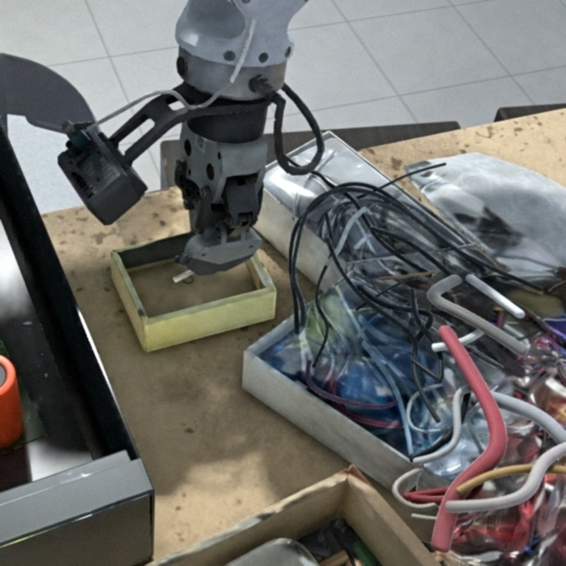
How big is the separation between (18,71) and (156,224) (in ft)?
2.726

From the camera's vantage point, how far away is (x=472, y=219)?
0.796 m

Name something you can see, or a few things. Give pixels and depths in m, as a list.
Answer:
- tangled cables (492,462): 0.582 m
- white box (301,407): 0.684 m

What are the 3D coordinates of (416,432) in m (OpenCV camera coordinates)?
(0.093, 0.104, 0.661)

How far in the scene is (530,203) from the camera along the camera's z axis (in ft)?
2.705

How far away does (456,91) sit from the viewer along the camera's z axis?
2210 mm

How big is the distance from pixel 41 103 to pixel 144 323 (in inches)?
34.74

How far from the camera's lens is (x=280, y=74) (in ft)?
2.112

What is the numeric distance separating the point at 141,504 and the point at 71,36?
184.1cm

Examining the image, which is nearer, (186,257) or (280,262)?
(186,257)

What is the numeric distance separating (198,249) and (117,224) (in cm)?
15.5

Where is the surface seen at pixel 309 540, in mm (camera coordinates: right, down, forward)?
(17, 163, 601)

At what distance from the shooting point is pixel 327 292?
0.720 metres

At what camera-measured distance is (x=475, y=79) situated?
224.8cm

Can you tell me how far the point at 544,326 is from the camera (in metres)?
0.700

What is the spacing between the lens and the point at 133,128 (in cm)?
64.2

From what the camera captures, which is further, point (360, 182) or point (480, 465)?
point (360, 182)

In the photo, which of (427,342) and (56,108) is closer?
(427,342)
